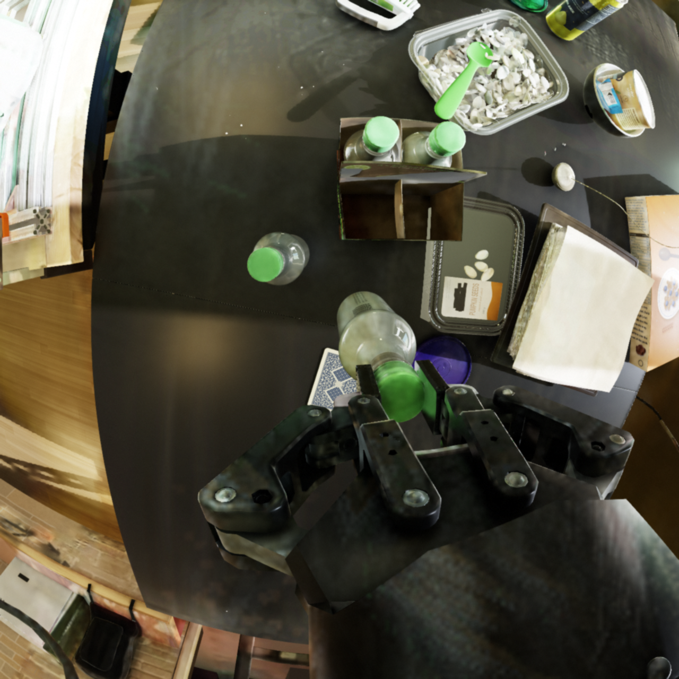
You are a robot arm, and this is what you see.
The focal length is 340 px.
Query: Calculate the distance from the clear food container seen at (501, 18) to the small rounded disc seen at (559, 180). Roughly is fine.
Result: The real-world distance between the clear food container seen at (501, 18) and the small rounded disc seen at (559, 180) is approximately 23 cm.
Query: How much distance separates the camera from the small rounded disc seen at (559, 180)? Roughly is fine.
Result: The camera sees the small rounded disc seen at (559, 180) at a depth of 35 cm.
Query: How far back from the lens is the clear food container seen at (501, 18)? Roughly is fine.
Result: The camera sees the clear food container seen at (501, 18) at a depth of 25 cm.
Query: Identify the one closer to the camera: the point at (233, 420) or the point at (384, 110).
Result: In the comparison between the point at (233, 420) and the point at (384, 110), the closer to the camera is the point at (384, 110).
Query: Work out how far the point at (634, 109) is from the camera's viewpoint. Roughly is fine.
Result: From where the picture was taken, the point at (634, 109) is about 25 cm away.
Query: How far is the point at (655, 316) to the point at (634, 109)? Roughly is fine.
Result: Taking depth into account, the point at (655, 316) and the point at (634, 109) are 32 cm apart.
